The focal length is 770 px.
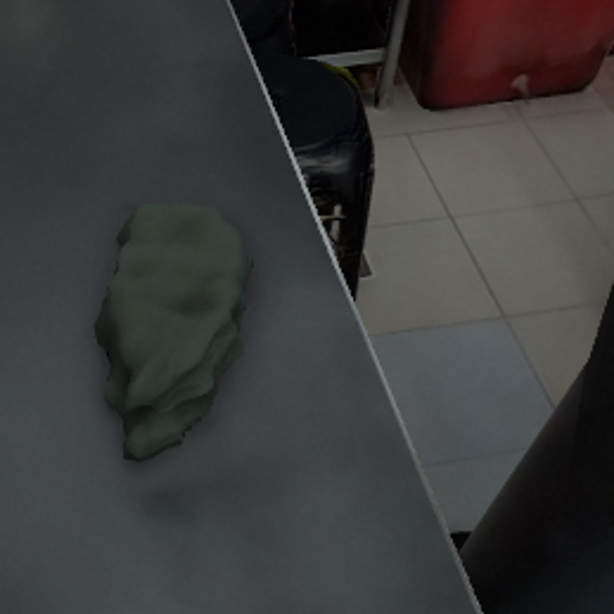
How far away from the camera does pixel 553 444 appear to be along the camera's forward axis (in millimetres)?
598

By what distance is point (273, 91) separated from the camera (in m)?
1.321

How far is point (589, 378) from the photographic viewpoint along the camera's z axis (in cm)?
9.3

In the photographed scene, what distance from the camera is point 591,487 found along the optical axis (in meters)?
0.089

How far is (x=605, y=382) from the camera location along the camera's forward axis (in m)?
0.087

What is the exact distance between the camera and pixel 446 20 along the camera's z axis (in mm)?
1875
